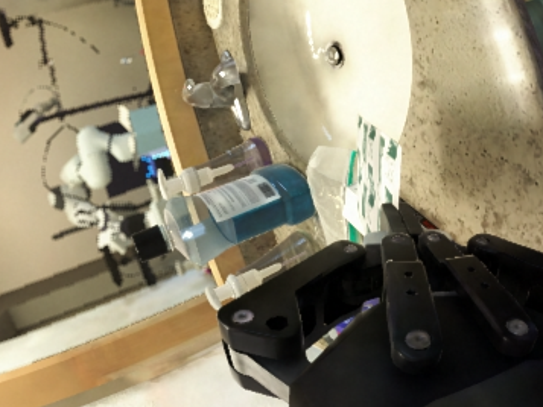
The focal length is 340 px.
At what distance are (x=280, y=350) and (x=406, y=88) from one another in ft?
1.46

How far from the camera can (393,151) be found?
15.4 cm

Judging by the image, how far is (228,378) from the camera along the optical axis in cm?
53.5

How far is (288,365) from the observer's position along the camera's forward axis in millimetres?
82

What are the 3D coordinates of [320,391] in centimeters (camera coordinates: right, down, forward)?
(0.9, 4.0, 6.6)

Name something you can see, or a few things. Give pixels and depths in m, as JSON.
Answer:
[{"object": "blue mouthwash bottle", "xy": [269, 204], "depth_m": 0.480}, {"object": "tablet strip", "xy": [384, 166], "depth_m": 0.170}]

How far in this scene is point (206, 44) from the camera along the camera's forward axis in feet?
2.10

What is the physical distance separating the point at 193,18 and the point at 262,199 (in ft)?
1.39

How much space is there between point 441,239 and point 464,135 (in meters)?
0.19

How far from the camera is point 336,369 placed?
0.07 m

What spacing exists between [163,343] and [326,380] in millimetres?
612

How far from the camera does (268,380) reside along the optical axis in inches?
3.24

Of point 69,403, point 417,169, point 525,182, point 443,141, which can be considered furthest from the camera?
point 69,403

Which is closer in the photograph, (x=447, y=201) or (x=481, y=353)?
(x=481, y=353)

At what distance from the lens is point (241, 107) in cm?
60.6

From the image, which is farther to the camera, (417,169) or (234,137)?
(234,137)

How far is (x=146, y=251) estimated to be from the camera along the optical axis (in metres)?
0.44

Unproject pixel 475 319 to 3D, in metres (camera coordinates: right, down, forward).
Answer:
(0.052, 0.032, 0.076)
